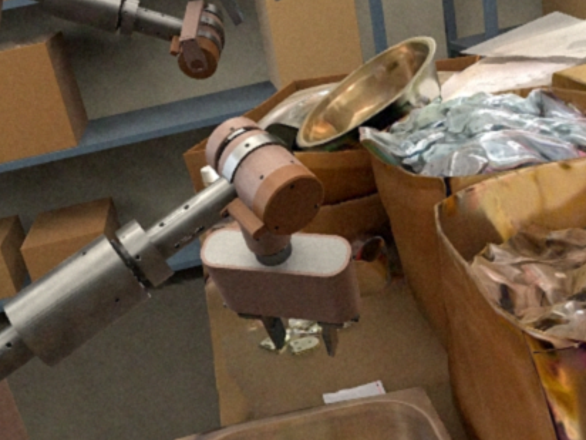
How far from the camera would you say the surface at column 32, row 323 is?
A. 20 inches
B. 29 inches
C. 43 inches
A.
How far from the camera would you say the surface at column 317, row 238 is?
A. 93 inches
B. 50 inches
C. 15 inches
D. 27 inches
D.
How far from the camera would you say the surface at column 488, row 194 is?
A. 29 inches
B. 57 inches
A.
How far from the camera would you say the surface at column 556, row 148 is?
A. 127 inches
B. 17 inches
C. 64 inches
D. 33 inches
D.
